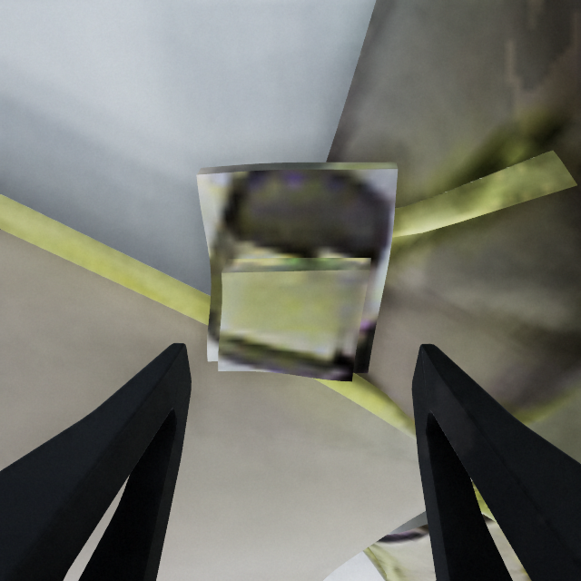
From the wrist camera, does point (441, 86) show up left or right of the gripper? Right.
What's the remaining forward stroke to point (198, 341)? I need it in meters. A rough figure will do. Approx. 0.02 meters.
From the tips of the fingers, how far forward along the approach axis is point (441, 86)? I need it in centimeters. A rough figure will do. Approx. 2 centimeters.
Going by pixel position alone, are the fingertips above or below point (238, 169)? Below.
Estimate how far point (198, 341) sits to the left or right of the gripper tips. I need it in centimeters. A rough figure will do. Left by 3 centimeters.
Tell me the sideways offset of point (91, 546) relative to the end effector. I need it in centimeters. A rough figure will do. Left by 8 centimeters.
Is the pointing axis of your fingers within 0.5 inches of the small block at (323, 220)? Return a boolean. False
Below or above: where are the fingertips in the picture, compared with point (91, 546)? Above.
